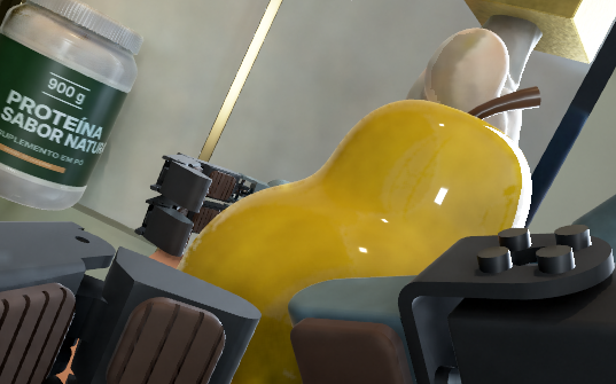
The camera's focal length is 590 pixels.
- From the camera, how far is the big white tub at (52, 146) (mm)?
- 511 mm
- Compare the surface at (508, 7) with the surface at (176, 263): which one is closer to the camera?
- the surface at (508, 7)
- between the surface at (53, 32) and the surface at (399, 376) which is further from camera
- the surface at (53, 32)
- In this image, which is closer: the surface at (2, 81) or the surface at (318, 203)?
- the surface at (318, 203)
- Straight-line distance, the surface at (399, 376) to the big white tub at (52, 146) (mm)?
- 498 mm
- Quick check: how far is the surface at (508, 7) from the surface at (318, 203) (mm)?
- 144 mm
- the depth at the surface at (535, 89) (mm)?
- 155 mm
